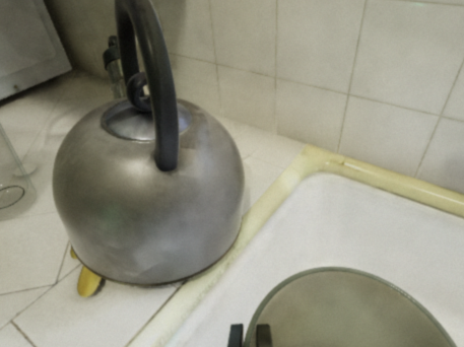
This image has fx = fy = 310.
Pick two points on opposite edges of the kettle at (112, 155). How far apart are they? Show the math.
Physical size ~ 15.0 cm
Endpoints: (52, 192), (198, 105)
Apparent size = sqrt((198 - 52)**2 + (192 - 105)**2) = 170 px
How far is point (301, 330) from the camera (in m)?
0.203
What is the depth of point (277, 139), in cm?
49.3
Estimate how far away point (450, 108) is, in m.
0.340
